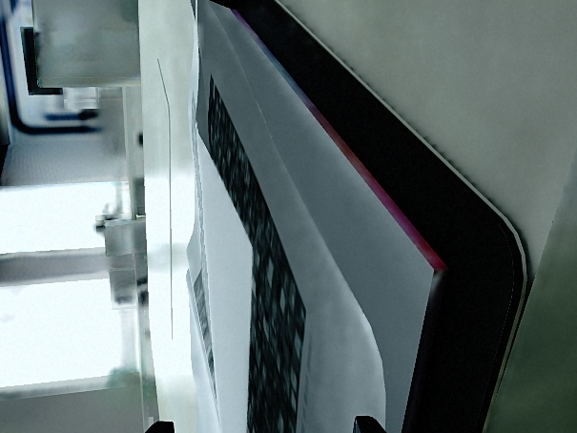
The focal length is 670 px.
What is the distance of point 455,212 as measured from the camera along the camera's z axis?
0.104 meters

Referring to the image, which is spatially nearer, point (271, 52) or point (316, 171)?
point (316, 171)

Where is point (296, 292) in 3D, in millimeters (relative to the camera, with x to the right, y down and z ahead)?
(2, 20, 179)

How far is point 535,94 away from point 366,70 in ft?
0.198

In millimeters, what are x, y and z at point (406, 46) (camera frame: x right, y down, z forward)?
(21, -31, 123)

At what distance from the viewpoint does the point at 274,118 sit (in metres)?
0.207

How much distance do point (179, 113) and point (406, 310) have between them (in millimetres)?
461

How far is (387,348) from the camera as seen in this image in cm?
12.7

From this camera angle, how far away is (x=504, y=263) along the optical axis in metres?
0.091

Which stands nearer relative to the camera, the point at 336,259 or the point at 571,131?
the point at 571,131

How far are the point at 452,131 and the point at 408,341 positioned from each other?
0.122 ft

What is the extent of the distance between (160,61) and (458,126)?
66.6 cm

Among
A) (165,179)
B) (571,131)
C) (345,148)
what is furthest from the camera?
(165,179)

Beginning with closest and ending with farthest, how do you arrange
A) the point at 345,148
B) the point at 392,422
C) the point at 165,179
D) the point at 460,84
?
the point at 460,84
the point at 392,422
the point at 345,148
the point at 165,179

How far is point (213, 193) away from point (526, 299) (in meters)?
0.075

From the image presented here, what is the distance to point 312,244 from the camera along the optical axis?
0.149 meters

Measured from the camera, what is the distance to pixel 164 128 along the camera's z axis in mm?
706

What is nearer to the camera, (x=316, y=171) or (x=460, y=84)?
(x=460, y=84)

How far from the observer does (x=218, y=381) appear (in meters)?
0.155

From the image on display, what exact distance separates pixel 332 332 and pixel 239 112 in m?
0.134

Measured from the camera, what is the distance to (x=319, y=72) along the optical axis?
0.167 metres

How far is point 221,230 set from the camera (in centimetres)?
13.6

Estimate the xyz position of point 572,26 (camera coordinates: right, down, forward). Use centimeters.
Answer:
(3.3, -2.2, 7.8)
